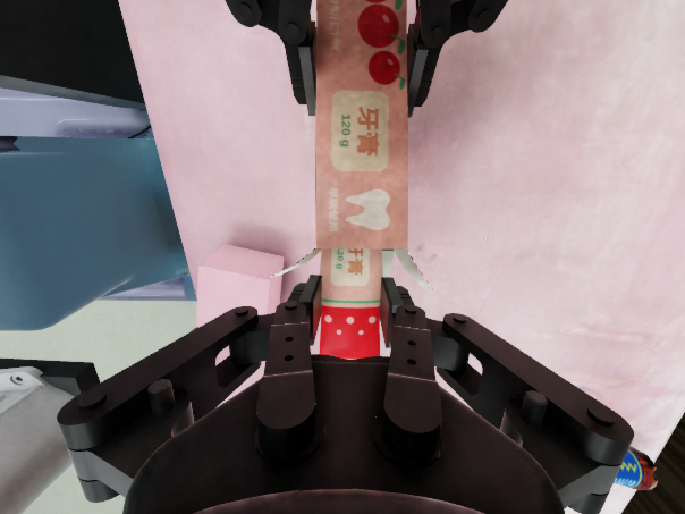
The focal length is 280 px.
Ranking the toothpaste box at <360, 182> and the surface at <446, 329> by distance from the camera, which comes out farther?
the toothpaste box at <360, 182>
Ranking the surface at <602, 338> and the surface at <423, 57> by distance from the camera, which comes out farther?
the surface at <602, 338>
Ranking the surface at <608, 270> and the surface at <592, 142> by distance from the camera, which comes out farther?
the surface at <608, 270>
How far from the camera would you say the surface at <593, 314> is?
0.35 m
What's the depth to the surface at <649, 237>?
0.30 m
